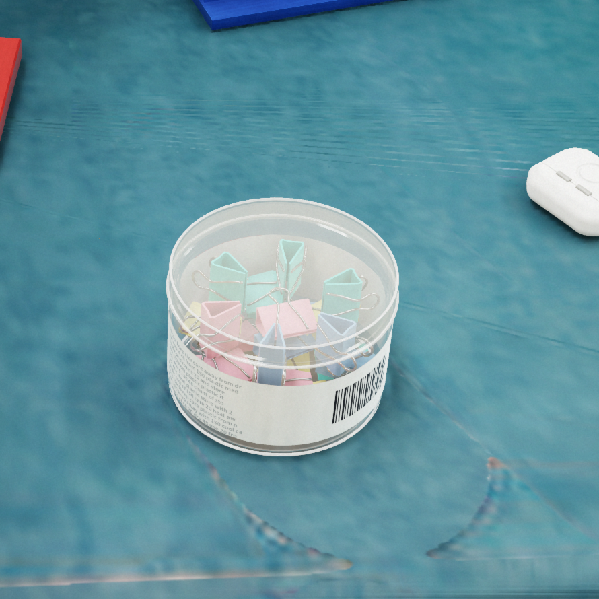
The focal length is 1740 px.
The distance between the lens and the white earbud case at (x=587, y=211) is 881 millimeters.
The distance between the lens and pixel (x=482, y=213) is 903 millimeters.
The distance between the lens and pixel (x=311, y=89) is 976 millimeters.
The distance between the lens and pixel (x=21, y=317) is 821 millimeters.
The distance between the lens and pixel (x=360, y=120) is 957 millimeters.
The distance between the lens and pixel (x=317, y=81) is 982 millimeters.
distance from pixel (x=311, y=89) to the white earbud case at (x=587, y=211) is roughly 183 millimeters
